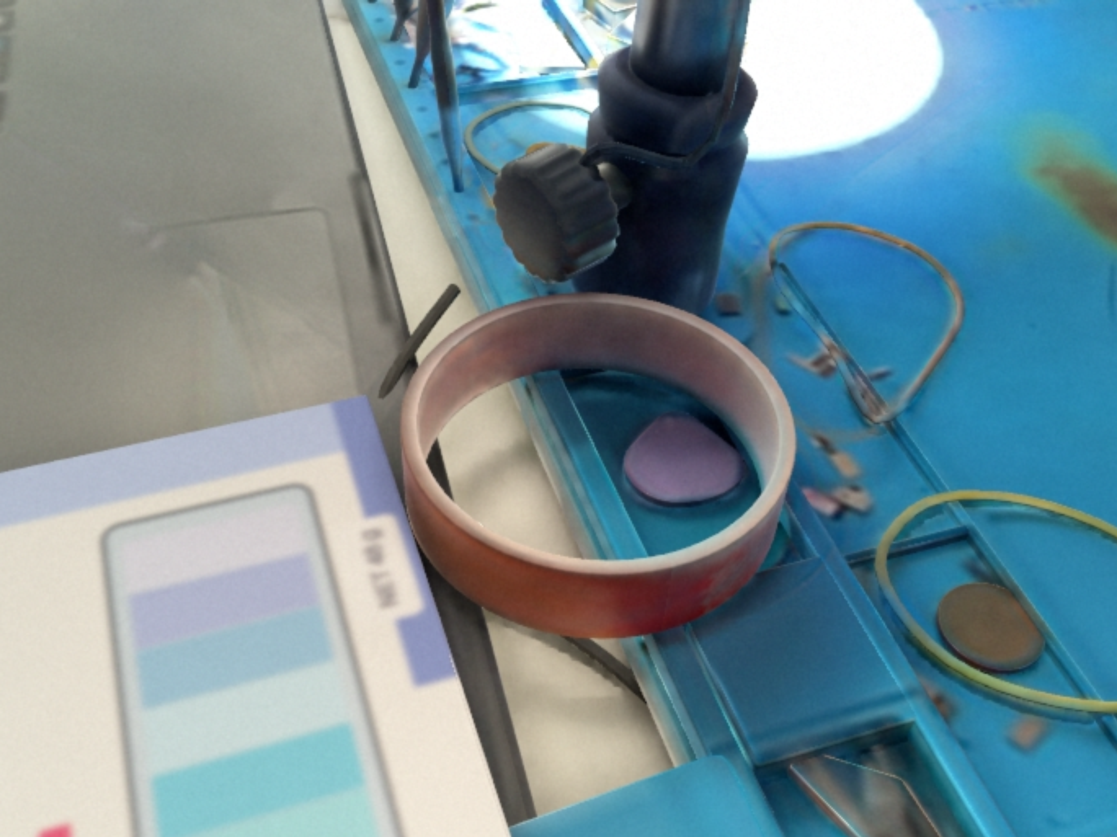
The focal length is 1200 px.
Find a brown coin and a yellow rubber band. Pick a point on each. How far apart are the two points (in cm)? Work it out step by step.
Brown coin: at (1005, 628), depth ≈ 25.8 cm
Yellow rubber band: at (925, 640), depth ≈ 25.2 cm
Offset in the image plane ≈ 1.9 cm
Depth offset = 25.8 - 25.2 = 0.6 cm
Total distance = sqrt(offset in the image plane^2 + depth offset^2) = sqrt(1.9^2 + 0.6^2) = 2.0 cm
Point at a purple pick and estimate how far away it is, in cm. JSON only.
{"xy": [650, 465], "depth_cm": 28.4}
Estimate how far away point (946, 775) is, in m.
0.230
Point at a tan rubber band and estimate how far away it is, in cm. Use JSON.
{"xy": [928, 367], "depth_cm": 31.3}
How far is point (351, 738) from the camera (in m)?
0.215
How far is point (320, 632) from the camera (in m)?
0.230
